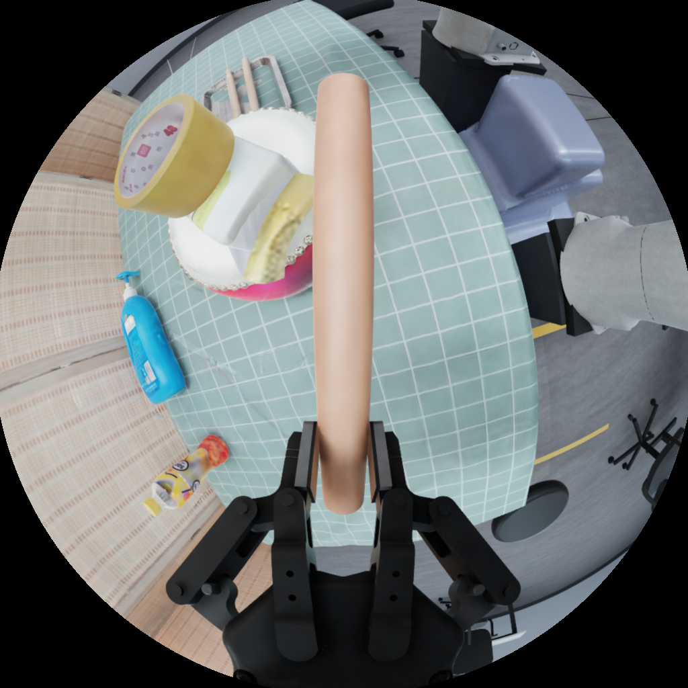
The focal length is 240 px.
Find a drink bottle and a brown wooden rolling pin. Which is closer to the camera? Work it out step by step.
Drink bottle: at (177, 478), depth ≈ 29.1 cm
Brown wooden rolling pin: at (336, 158), depth ≈ 7.6 cm
Comparison: 7.6 < 29.1
Closer: brown wooden rolling pin
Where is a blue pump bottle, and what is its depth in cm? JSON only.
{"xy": [140, 321], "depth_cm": 34.5}
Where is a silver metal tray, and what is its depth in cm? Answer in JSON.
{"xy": [278, 81], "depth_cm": 23.3}
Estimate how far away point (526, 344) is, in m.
0.273
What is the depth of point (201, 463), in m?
0.354
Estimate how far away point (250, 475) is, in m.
0.436
